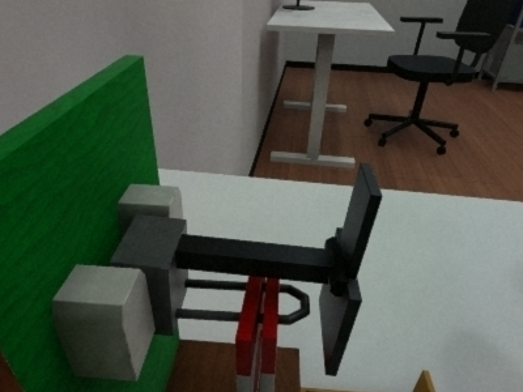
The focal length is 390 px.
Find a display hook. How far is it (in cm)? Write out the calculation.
Pixel: (166, 252)
Edges: (133, 218), (358, 271)
Apparent size = √((358 - 133)² + (271 - 218)²) = 231 px
Real size ≈ 8.1 cm
Depth = focal length · real size / apparent size = 390 · 8.1 / 231 = 13.7 cm
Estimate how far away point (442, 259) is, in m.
0.457
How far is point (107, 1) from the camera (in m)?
0.485
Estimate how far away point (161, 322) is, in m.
0.137
